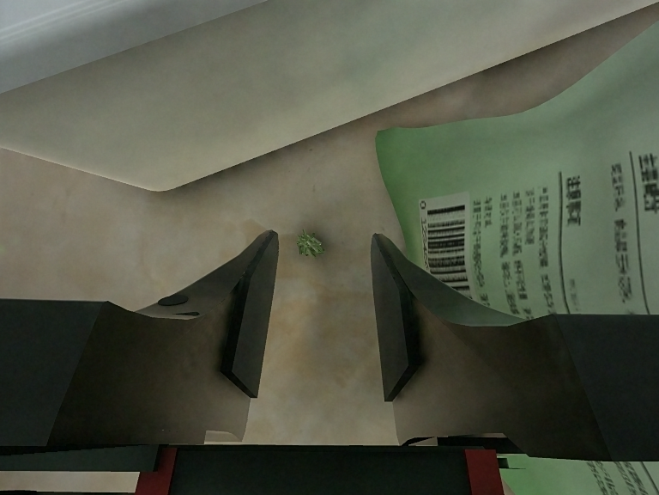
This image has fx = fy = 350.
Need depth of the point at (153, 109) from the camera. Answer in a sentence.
The camera sees the point at (153, 109) at a depth of 10.5 centimeters.

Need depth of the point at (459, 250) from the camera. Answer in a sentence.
The camera sees the point at (459, 250) at a depth of 15.4 centimeters.

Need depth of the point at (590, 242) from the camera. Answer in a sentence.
The camera sees the point at (590, 242) at a depth of 11.9 centimeters.

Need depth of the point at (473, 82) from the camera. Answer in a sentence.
The camera sees the point at (473, 82) at a depth of 20.7 centimeters.

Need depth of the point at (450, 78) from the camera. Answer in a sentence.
The camera sees the point at (450, 78) at a depth of 18.8 centimeters.

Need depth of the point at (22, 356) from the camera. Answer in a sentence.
The camera sees the point at (22, 356) at a depth of 3.3 centimeters.

